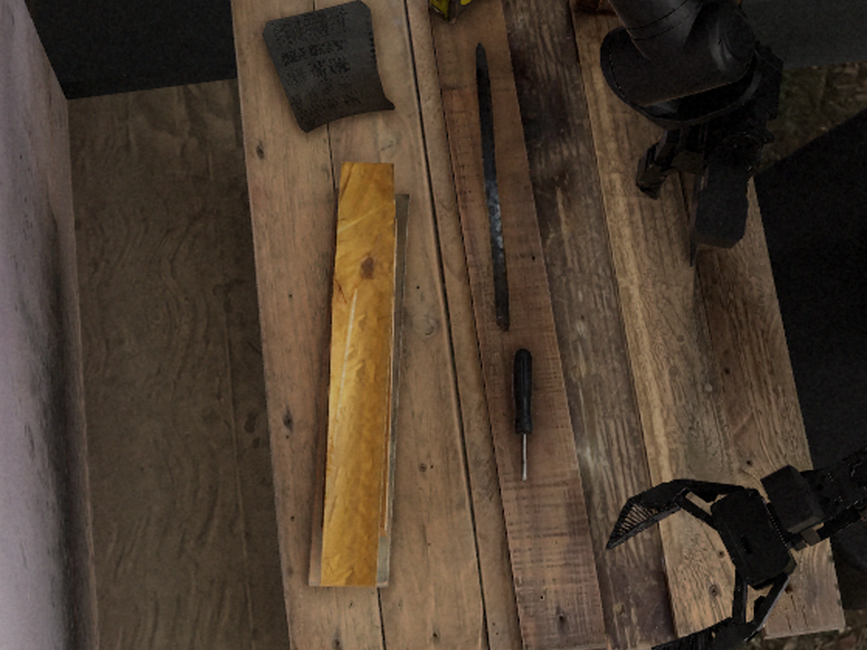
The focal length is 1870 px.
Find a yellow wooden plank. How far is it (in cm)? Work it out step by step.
Position in the image: (373, 199)
Endpoints: (347, 586), (369, 163)
Size in pixels = sqrt((369 - 347)**2 + (586 - 163)**2) = 424 px
Actual size ~ 43.6 cm
Distance = focal length * actual size / size in pixels = 1870 * 43.6 / 424 = 192.3 cm
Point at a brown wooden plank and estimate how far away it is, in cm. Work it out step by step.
Position in the image: (542, 517)
Endpoints: (468, 278), (545, 267)
Size in pixels = sqrt((545 - 468)**2 + (278 - 267)**2) = 78 px
Actual size ~ 8.1 cm
Distance = focal length * actual size / size in pixels = 1870 * 8.1 / 78 = 194.2 cm
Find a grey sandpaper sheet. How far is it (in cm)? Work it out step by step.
Position in the image: (317, 64)
Endpoints: (280, 79), (375, 54)
Size in pixels = sqrt((375 - 280)**2 + (79 - 54)**2) = 98 px
Actual size ~ 10.9 cm
Distance = focal length * actual size / size in pixels = 1870 * 10.9 / 98 = 208.0 cm
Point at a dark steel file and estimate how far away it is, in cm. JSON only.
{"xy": [503, 321], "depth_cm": 190.0}
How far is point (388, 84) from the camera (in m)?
2.03
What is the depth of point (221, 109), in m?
2.89
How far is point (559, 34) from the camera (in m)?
2.06
